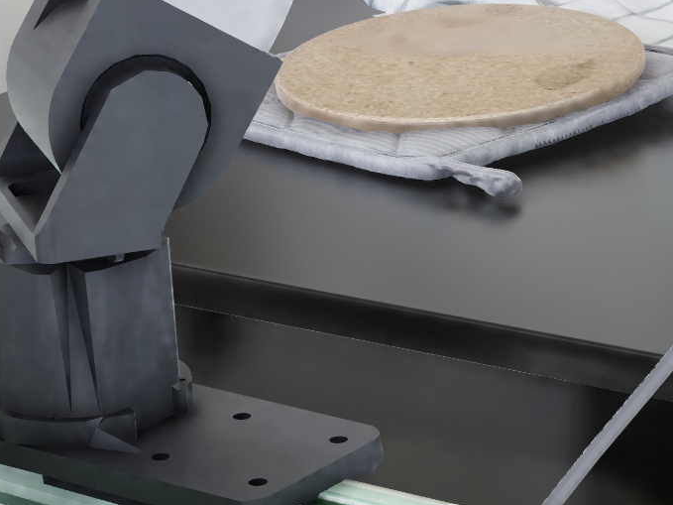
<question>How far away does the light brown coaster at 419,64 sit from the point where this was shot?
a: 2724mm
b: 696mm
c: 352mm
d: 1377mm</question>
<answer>d: 1377mm</answer>
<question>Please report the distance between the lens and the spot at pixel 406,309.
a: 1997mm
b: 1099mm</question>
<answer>b: 1099mm</answer>
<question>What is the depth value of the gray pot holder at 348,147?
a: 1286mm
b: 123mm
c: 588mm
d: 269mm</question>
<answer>a: 1286mm</answer>
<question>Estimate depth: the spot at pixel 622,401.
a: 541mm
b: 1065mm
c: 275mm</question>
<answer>b: 1065mm</answer>
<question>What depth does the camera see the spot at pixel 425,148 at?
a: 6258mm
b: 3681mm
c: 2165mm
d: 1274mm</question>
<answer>d: 1274mm</answer>
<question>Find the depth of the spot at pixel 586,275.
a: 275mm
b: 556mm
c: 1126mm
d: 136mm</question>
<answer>c: 1126mm</answer>
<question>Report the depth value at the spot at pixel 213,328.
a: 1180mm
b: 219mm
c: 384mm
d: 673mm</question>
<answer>a: 1180mm</answer>
